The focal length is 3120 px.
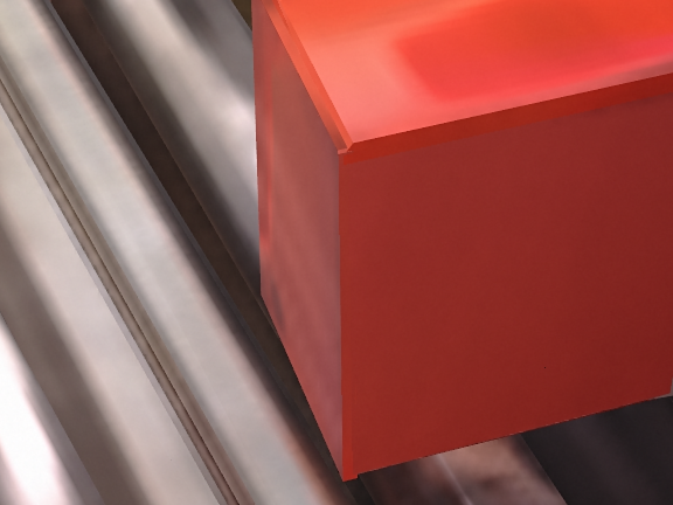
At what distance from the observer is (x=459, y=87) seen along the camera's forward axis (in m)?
0.575

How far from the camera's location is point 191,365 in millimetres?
669

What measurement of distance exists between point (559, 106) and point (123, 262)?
16.1 cm

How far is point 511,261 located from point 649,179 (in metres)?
0.030

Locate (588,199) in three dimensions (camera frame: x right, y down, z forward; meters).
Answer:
(0.047, -0.010, 0.587)

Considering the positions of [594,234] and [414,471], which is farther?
[414,471]

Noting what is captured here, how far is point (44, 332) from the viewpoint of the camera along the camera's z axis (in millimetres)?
688

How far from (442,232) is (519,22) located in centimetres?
4.5

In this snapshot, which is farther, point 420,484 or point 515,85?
point 420,484

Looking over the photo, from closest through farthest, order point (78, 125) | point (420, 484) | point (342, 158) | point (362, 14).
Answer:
point (342, 158)
point (362, 14)
point (420, 484)
point (78, 125)

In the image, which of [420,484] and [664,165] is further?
[420,484]

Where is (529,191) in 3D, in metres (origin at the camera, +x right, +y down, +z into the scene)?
(0.036, -0.011, 0.580)

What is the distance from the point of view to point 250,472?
25.13 inches

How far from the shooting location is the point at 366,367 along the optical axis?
590 mm

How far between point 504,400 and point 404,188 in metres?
0.058

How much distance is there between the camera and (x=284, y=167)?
23.99 inches

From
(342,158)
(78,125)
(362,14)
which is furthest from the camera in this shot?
(78,125)

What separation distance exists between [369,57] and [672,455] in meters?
0.184

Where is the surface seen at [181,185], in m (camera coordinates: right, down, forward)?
(-0.042, -0.018, 0.836)

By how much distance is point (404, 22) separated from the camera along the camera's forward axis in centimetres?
59.4

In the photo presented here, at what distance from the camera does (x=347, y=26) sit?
59.4cm

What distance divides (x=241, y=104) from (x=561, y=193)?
0.185 m

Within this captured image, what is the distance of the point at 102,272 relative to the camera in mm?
710
